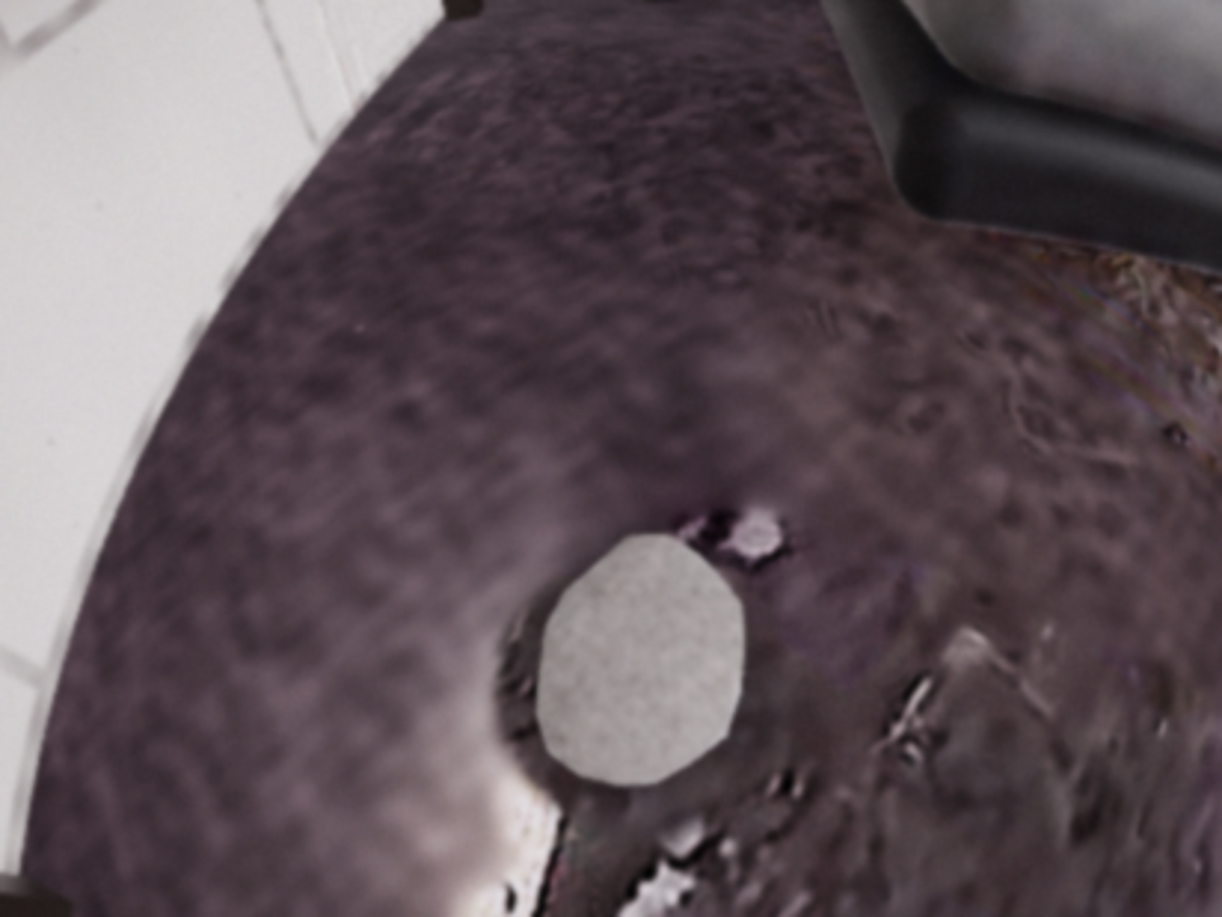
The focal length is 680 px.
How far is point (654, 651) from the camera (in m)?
0.21
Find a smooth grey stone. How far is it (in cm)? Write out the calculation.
Location: (609, 687)
Opposite edges: (542, 658), (743, 658)
Span in pixels = 743 − 542 = 201 px
Real span ≈ 6.5 cm
Distance from the camera = focal length × real span ÷ span in pixels = 680 × 6.5 ÷ 201 = 22.0 cm
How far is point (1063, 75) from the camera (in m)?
0.19
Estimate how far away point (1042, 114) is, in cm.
21.5
